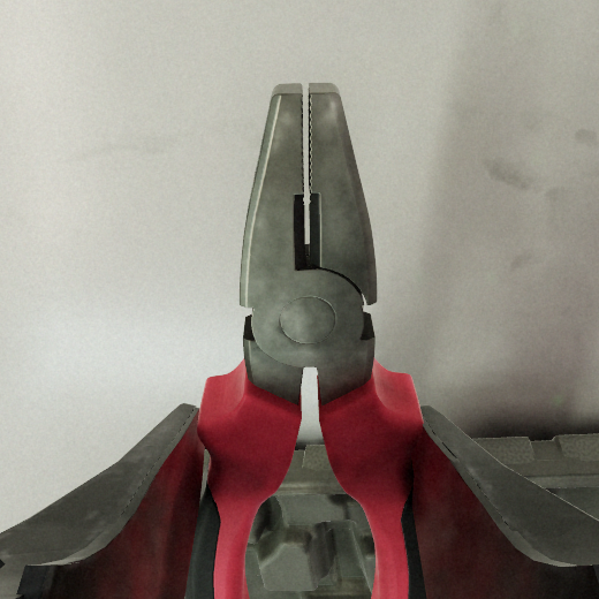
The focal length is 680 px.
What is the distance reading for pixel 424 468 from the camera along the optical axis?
0.425 ft

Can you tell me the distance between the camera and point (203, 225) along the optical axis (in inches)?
7.72

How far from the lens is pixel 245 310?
0.21 metres

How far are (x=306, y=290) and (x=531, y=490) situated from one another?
1.90 inches

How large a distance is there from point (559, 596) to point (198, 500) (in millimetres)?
88

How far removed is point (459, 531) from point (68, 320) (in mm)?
154

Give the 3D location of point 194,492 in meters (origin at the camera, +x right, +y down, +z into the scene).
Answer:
(-0.021, 0.039, 0.136)

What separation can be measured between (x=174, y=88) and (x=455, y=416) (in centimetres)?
13.5

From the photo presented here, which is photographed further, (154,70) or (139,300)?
(139,300)

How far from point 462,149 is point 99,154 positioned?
9.9 centimetres

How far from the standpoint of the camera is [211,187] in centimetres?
19.0

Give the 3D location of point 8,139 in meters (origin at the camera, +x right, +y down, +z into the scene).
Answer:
(-0.081, -0.044, 0.188)

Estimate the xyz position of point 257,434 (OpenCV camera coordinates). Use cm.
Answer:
(-0.8, 2.6, 13.0)

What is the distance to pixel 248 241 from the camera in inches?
4.48

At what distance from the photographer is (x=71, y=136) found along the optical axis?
18.6 cm

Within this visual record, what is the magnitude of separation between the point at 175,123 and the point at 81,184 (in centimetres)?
3.5

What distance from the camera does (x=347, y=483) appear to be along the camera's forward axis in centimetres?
13.4

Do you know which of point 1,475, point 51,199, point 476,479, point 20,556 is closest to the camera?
point 20,556

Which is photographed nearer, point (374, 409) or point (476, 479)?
point (476, 479)

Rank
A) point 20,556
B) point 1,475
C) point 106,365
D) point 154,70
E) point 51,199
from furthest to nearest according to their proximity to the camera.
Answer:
point 1,475 > point 106,365 > point 51,199 > point 154,70 > point 20,556

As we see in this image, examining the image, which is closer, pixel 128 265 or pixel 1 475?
pixel 128 265

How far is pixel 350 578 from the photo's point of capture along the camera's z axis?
0.877 feet

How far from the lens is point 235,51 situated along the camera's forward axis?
170mm
